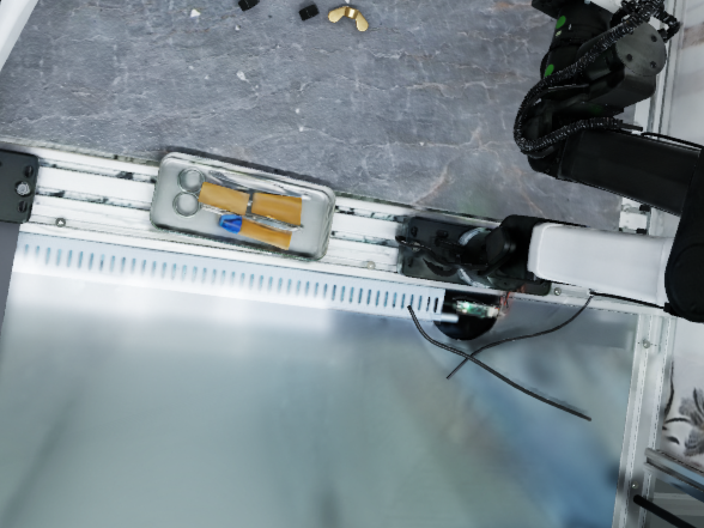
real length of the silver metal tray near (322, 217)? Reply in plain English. Around 0.202 m long.
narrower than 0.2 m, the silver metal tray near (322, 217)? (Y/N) Y
